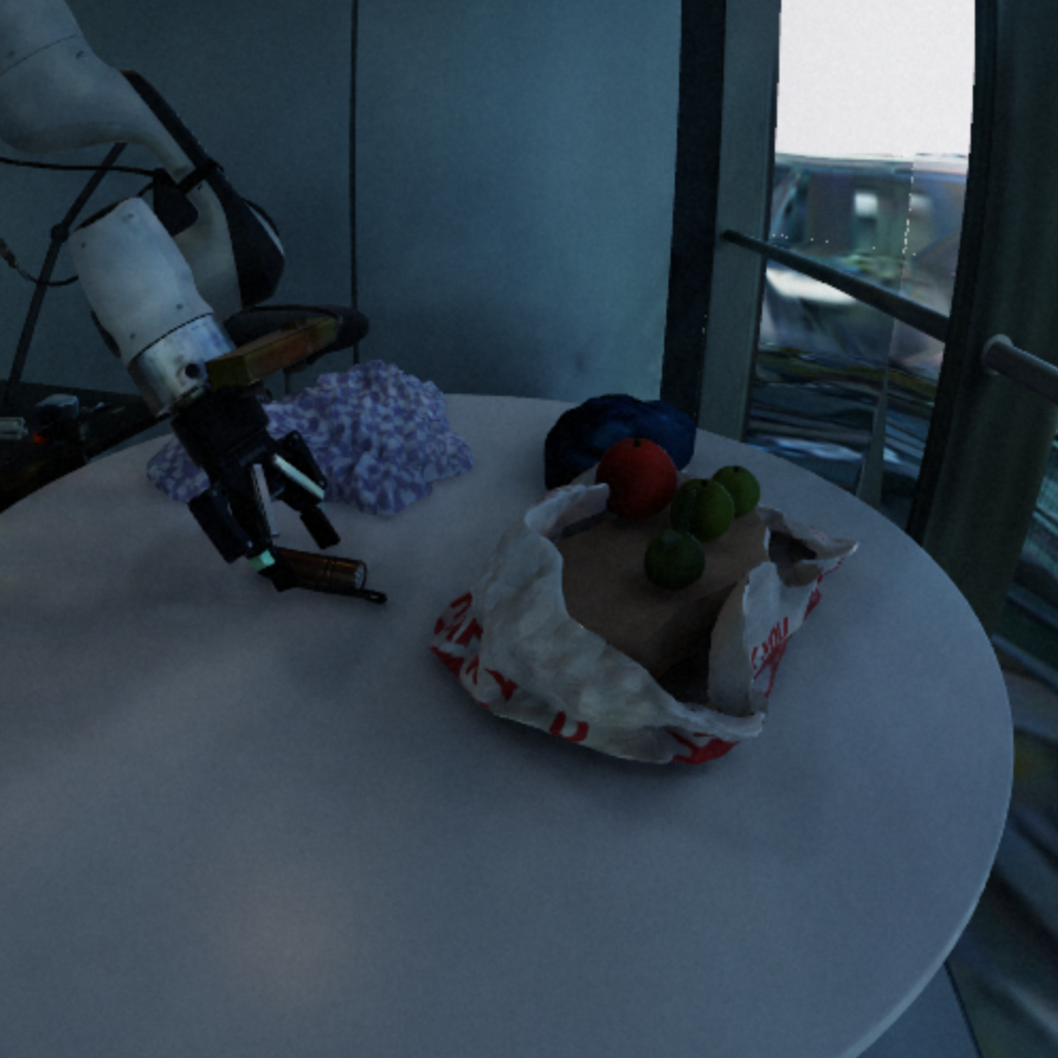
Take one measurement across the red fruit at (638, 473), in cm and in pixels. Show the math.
True size ≈ 6.5 cm
Edges: (617, 517), (655, 442)
Size in the image = sqrt((655 - 617)^2 + (517 - 442)^2) = 84 px
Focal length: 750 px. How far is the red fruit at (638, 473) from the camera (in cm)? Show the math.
Depth = focal length * true size / size in the image = 750 * 6.5 / 84 = 58.0 cm
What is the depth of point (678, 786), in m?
0.419
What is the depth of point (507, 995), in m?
0.291
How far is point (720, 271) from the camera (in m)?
2.243
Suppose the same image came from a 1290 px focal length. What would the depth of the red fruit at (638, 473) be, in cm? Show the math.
Depth = focal length * true size / size in the image = 1290 * 6.5 / 84 = 99.8 cm
